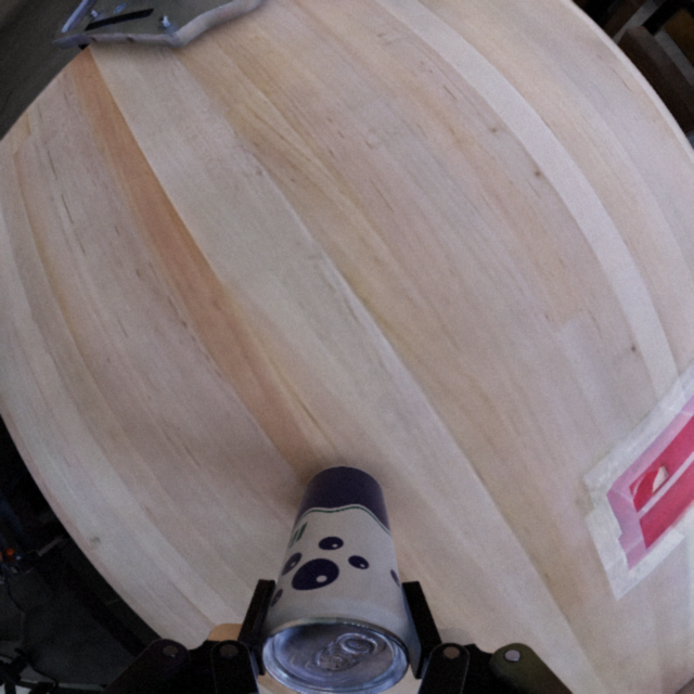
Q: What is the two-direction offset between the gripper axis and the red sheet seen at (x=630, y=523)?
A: Right: 263 millimeters / down: 60 millimeters.
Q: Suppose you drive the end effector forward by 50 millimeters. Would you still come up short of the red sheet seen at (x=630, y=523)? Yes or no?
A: Yes.
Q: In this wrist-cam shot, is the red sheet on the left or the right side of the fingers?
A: Right.
